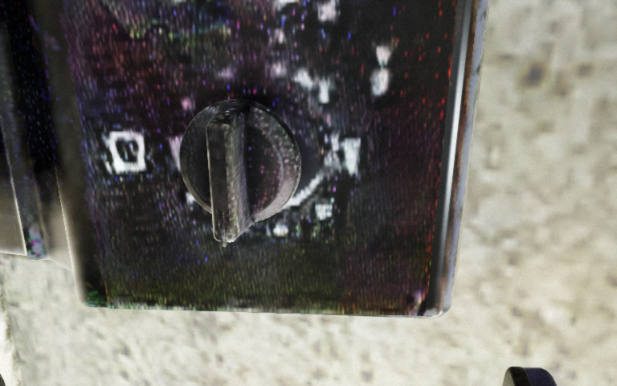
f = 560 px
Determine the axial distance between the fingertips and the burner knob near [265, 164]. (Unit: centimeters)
8.5 centimeters
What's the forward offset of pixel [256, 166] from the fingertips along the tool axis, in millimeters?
85 millimeters
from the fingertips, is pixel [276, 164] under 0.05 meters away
No
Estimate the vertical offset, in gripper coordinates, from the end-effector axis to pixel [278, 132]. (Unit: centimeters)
Up 1.7 centimeters
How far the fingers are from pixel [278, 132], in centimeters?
8.9 centimeters
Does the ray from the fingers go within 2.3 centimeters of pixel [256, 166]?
Yes
